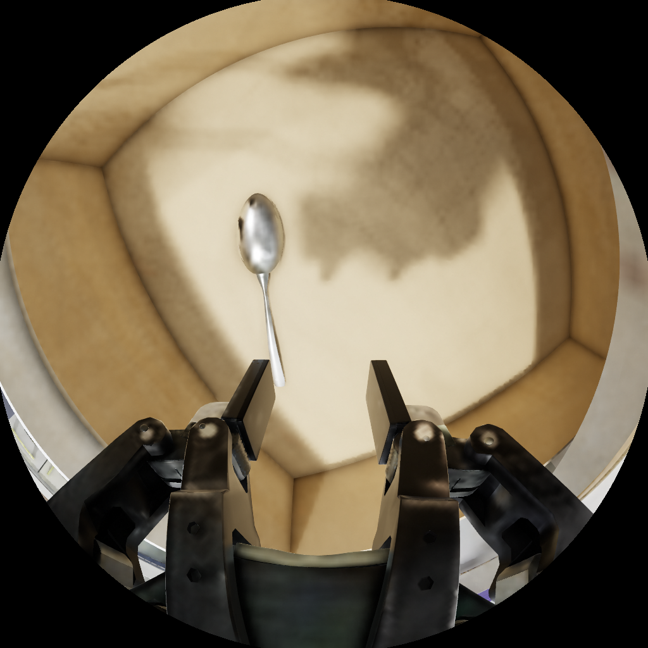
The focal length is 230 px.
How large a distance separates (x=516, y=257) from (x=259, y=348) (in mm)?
259

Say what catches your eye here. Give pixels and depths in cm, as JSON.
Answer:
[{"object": "metal spoon", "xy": [250, 225], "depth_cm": 14.0}]

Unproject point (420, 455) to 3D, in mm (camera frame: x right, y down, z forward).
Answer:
(23, 31, 44)

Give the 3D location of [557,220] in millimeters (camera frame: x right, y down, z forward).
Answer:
(271, -120, 143)

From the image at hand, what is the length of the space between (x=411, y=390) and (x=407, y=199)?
0.171m

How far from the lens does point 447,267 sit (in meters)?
0.164

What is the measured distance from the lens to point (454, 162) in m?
0.132

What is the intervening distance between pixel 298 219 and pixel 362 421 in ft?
0.642

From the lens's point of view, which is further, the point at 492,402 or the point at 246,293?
the point at 492,402

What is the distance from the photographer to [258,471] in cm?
20.1

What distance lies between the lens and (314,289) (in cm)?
16.8

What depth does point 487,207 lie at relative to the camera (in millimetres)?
145

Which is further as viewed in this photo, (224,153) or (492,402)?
(492,402)

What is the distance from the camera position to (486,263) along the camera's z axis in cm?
16.3

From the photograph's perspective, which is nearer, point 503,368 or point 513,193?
point 513,193

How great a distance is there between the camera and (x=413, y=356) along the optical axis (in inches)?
7.57

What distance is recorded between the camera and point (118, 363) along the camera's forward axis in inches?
4.33

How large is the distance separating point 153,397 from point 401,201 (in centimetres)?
23.6
